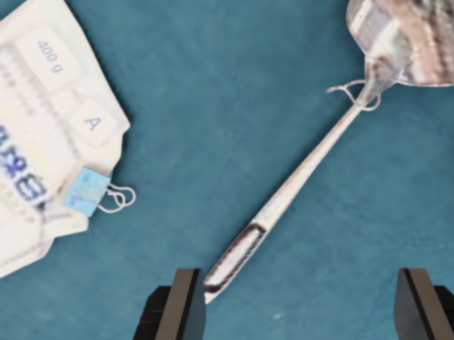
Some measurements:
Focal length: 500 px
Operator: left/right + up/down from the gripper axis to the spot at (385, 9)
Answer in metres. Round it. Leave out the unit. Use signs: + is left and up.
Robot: (-0.05, 0.06)
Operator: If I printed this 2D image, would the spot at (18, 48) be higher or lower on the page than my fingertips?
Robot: higher
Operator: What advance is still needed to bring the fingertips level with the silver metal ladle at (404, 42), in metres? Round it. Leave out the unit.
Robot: 0.17
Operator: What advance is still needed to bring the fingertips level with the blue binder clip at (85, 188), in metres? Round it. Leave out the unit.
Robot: 0.15
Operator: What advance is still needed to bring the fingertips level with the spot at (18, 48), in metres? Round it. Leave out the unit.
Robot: 0.17
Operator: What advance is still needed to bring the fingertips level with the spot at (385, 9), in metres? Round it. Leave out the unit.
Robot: 0.17
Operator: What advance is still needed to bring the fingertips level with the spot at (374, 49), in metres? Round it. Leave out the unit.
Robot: 0.16
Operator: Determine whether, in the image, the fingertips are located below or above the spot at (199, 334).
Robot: above
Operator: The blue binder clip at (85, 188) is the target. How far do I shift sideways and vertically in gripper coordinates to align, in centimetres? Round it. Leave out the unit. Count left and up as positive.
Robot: (13, -5)
